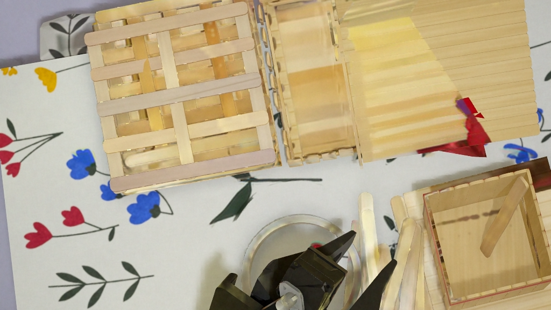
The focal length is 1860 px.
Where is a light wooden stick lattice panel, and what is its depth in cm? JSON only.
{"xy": [97, 62], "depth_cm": 127.1}
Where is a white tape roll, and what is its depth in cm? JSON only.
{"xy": [331, 226], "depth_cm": 124.5}
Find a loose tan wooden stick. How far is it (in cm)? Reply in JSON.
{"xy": [485, 248], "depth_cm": 123.4}
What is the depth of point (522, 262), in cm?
123.9
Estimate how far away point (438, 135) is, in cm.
118.0
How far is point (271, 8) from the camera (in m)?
1.277
